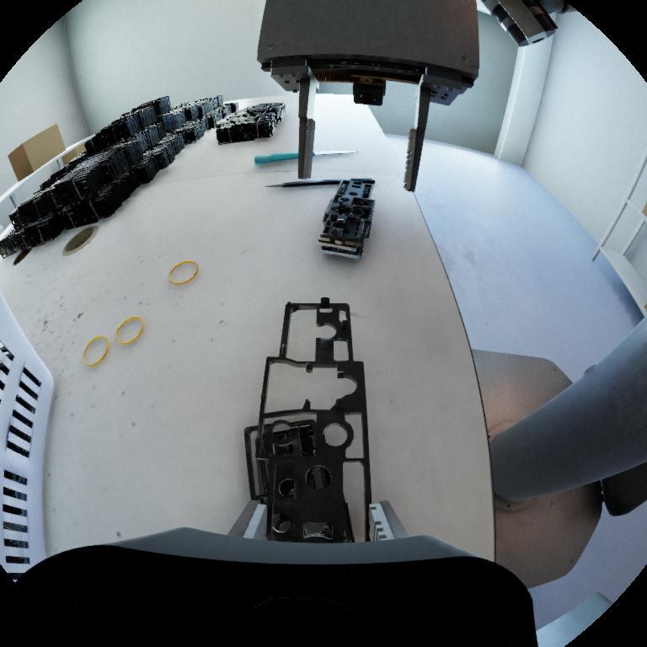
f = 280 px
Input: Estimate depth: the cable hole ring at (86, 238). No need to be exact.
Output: It's about 33 cm away.
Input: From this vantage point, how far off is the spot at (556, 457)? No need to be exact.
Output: Roughly 25 cm from the viewpoint.
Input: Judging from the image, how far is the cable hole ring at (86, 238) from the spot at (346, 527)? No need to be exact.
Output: Estimated: 52 cm.
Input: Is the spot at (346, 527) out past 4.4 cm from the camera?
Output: yes
